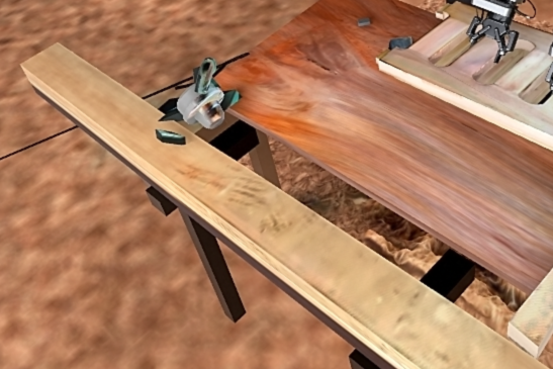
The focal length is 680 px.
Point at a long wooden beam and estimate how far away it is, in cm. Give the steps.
Pixel: (329, 261)
Opposite edges: (297, 302), (345, 232)
Span in pixels = sqrt((345 - 297)**2 + (302 - 232)**2) = 85 px
True span ~ 22.4 cm
Distance from the camera = focal length * true span / span in pixels = 680 * 22.4 / 85 = 179.2 cm
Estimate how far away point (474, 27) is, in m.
2.03
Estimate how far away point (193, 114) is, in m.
2.01
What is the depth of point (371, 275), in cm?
158.6
